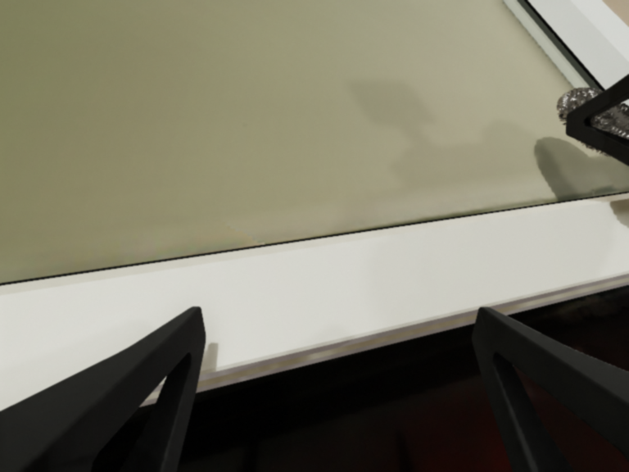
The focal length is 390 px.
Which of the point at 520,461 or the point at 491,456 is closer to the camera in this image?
the point at 520,461

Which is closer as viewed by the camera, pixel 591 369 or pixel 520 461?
pixel 591 369

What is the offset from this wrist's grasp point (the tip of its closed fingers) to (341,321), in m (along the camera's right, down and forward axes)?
(0.003, 0.008, 0.034)

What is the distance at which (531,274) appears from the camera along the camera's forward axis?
194 millimetres

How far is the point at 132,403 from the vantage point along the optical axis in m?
0.081

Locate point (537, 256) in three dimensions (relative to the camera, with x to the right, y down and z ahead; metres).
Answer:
(0.116, 0.010, 0.201)

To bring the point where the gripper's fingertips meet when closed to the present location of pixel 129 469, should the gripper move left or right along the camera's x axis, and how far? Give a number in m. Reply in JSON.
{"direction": "left", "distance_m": 0.054}

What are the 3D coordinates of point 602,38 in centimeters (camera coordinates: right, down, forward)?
(25.8, -17.7, 34.6)

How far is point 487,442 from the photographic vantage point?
288mm

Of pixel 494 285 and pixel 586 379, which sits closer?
pixel 586 379

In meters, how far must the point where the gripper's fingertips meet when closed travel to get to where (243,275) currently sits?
0.054

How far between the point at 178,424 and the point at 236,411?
0.173 metres

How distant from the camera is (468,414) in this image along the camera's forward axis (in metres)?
0.295

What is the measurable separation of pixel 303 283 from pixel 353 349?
1.72 inches

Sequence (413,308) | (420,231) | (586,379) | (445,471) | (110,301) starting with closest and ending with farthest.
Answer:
(586,379) < (110,301) < (413,308) < (420,231) < (445,471)

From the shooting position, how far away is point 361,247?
0.597ft

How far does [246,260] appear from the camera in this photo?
0.167m

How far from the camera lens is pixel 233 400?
0.267m

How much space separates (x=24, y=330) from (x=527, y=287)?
0.701 ft

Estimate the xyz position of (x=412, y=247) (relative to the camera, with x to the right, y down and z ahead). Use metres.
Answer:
(0.048, 0.005, 0.188)

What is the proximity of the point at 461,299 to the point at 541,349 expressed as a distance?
3.49 inches

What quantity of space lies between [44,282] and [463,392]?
0.948 feet

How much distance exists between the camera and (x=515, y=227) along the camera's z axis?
0.208 metres

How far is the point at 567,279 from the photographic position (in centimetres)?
19.7

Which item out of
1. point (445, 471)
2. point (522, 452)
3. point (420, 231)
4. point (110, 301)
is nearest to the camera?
point (522, 452)

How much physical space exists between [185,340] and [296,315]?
58 millimetres

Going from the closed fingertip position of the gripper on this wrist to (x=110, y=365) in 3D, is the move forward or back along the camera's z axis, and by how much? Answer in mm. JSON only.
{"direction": "back", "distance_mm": 45}
